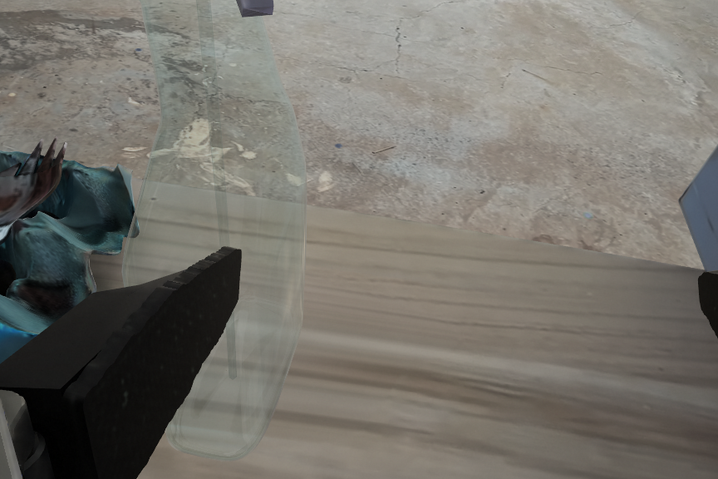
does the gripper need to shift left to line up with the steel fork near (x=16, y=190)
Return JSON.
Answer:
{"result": true}
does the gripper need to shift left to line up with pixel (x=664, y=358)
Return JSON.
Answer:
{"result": false}
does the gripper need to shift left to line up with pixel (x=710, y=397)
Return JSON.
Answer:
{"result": false}
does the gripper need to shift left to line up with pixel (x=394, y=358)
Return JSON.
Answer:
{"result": true}
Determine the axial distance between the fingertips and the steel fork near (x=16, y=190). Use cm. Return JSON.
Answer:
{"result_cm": 15.7}
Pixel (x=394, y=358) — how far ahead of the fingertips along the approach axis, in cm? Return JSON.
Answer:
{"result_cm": 14.3}
